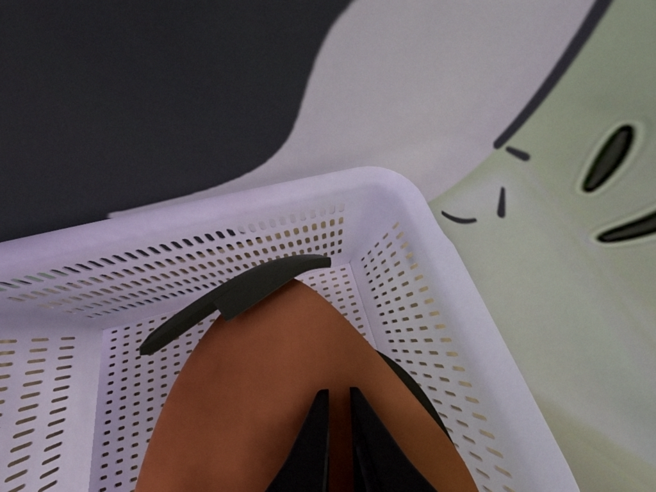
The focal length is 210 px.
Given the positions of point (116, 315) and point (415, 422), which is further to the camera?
point (116, 315)

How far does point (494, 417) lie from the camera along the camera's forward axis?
107 mm

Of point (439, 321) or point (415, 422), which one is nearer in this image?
point (415, 422)

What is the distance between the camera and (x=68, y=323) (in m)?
0.19

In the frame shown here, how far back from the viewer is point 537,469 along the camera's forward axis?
0.311 feet

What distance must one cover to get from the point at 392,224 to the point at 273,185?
3.63 inches

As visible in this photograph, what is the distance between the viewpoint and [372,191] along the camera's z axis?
15.2 cm

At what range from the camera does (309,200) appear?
0.473 ft

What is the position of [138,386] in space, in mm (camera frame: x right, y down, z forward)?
(-175, 129, 189)

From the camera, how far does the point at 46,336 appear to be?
0.17 meters

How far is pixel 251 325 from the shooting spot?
0.08 meters

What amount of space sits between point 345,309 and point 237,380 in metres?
0.15

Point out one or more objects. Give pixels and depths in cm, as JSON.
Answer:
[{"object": "white plastic basket", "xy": [495, 375], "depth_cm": 10.7}]

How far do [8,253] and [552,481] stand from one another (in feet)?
1.03

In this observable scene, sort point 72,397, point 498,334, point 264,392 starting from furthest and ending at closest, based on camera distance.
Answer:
1. point 72,397
2. point 498,334
3. point 264,392

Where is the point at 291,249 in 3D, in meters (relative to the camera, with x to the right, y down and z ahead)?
(-0.033, 0.003, 0.188)

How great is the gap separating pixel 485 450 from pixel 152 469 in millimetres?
158

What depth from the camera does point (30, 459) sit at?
148mm
